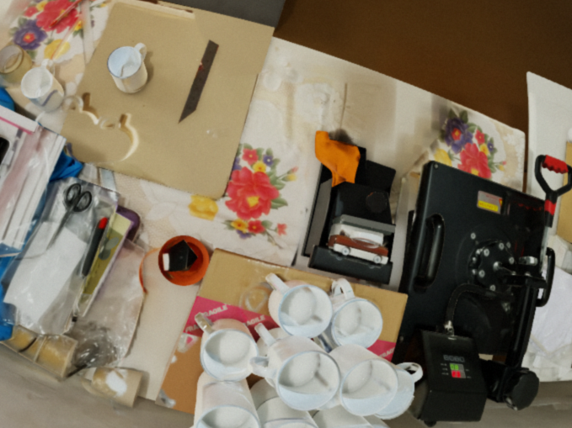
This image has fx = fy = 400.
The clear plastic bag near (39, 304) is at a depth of 71.9 centimeters.
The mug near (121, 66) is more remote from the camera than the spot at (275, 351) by 33.7 centimeters.
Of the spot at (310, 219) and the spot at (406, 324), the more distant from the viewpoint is the spot at (310, 219).
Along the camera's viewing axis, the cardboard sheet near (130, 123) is 87.1 centimeters out.
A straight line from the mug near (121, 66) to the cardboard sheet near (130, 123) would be 14.7 centimeters long.
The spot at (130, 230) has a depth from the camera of 82.7 centimeters.
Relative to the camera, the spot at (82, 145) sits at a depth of 84.3 centimeters.
